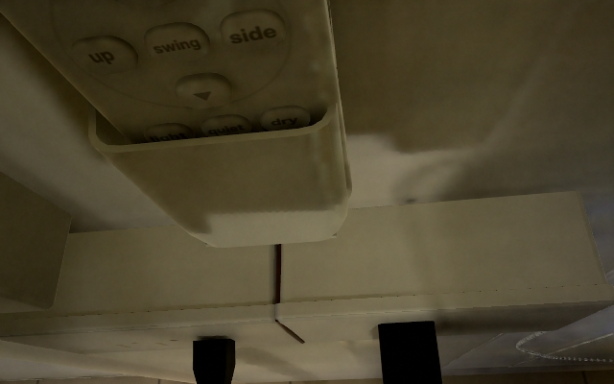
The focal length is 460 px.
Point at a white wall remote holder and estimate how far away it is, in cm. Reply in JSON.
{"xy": [291, 203], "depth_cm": 11.7}
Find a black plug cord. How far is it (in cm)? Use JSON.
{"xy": [216, 355], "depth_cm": 20.2}
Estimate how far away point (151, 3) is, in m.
0.064
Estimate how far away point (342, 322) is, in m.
0.182
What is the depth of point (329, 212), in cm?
12.4
